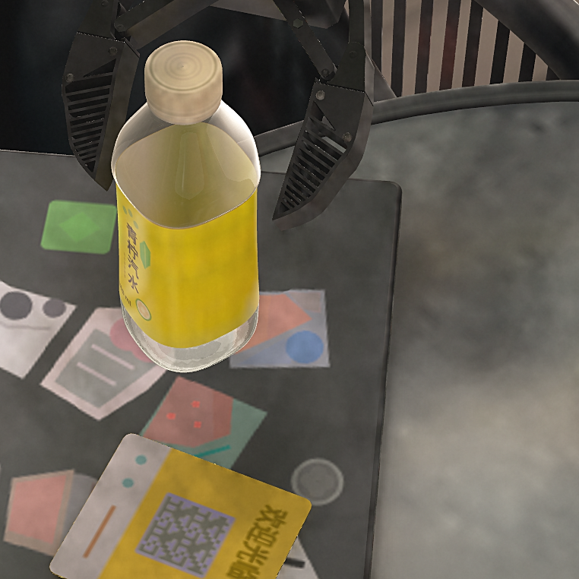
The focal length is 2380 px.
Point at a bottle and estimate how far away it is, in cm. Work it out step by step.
Pixel: (160, 232)
Endpoints: (118, 238), (256, 234)
Size in pixels = sqrt((256 - 118)^2 + (238 - 234)^2) = 138 px
Physical size: about 5.9 cm
Depth = focal length * physical size / size in pixels = 2380 * 5.9 / 138 = 101.8 cm
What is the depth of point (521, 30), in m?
1.266
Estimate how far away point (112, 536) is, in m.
1.000
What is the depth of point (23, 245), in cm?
110.7
